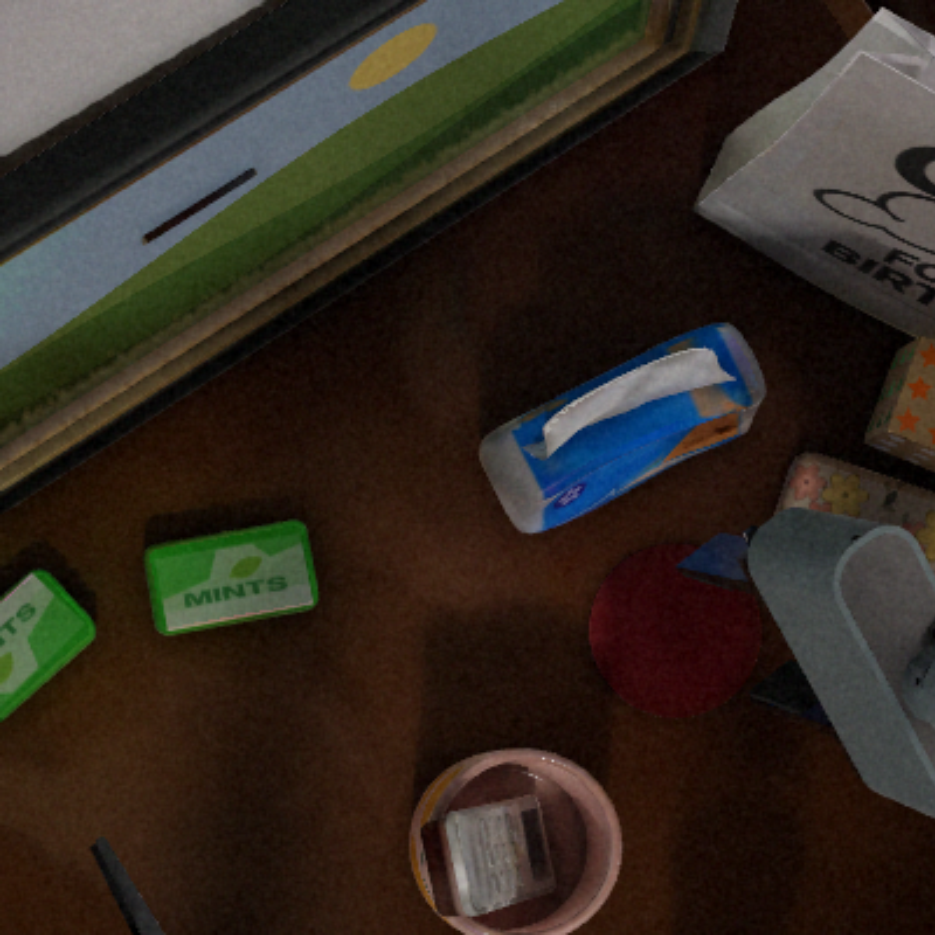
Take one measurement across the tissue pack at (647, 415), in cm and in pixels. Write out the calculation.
Real span ~ 14.8 cm
Edges: (495, 492), (757, 361)
Span in pixels = sqrt((757 - 495)**2 + (492 - 361)**2) = 293 px
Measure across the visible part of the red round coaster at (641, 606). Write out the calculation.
Real span ~ 9.3 cm
Edges: (605, 576), (737, 691)
Span in pixels = sqrt((737 - 605)**2 + (691 - 576)**2) = 175 px
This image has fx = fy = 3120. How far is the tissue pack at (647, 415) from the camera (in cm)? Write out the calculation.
Distance from the camera = focal length * real span / span in pixels = 3120 * 14.8 / 293 = 157.6 cm
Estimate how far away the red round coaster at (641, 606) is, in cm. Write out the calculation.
Distance from the camera = focal length * real span / span in pixels = 3120 * 9.3 / 175 = 165.8 cm
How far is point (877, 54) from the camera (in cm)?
133.7
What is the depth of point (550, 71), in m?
1.58
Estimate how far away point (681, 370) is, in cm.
155.5
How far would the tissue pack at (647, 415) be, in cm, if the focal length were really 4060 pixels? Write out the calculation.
Distance from the camera = focal length * real span / span in pixels = 4060 * 14.8 / 293 = 205.1 cm
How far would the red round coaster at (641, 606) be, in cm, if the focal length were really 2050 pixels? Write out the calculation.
Distance from the camera = focal length * real span / span in pixels = 2050 * 9.3 / 175 = 108.9 cm
